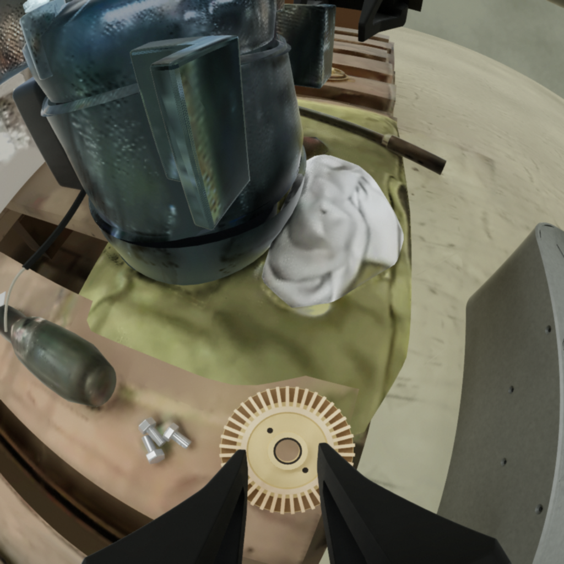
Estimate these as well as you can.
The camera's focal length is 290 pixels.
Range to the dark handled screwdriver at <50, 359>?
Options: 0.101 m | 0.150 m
0.101 m
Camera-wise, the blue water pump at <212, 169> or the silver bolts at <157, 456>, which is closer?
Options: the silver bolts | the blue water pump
the blue water pump
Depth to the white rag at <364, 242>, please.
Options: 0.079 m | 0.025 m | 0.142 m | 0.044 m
0.142 m
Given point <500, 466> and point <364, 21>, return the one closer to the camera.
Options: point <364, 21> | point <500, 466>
point <364, 21>
